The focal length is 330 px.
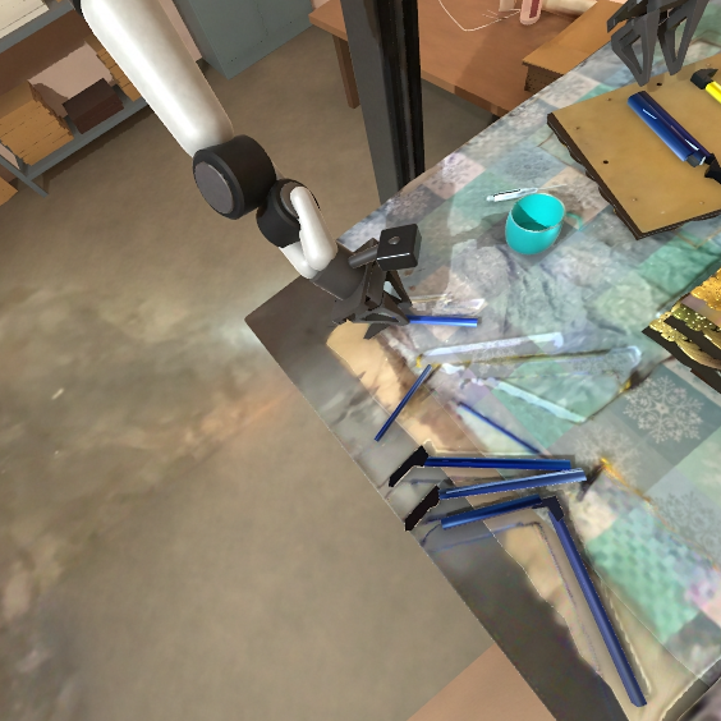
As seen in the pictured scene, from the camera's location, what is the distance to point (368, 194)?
5.449 ft

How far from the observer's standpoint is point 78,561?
1226mm

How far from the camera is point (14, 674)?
1113 millimetres

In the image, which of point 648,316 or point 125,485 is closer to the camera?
point 648,316

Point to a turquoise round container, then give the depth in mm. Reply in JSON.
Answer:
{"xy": [524, 234], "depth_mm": 473}

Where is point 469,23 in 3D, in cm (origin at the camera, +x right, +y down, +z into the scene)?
(42.4, -128.1, 133.8)

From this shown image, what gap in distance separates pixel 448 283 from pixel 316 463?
868 mm

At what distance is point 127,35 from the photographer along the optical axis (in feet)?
0.959

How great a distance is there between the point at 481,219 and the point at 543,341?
23.8 centimetres

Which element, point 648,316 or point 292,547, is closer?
point 648,316

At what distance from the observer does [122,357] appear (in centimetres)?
158.5

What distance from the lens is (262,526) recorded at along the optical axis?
3.707 ft

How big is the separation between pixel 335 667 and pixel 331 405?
3.042 feet

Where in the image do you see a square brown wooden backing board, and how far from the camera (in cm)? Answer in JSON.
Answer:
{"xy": [638, 169], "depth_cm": 50.3}

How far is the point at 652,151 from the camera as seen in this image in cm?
51.1

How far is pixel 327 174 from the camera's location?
1.785m

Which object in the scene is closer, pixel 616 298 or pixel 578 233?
pixel 616 298

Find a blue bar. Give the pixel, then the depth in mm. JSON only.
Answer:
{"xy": [417, 455], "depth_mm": 416}

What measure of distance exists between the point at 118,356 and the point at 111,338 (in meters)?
0.120

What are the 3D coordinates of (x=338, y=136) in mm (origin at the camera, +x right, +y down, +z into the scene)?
(-113, -1207, 1892)
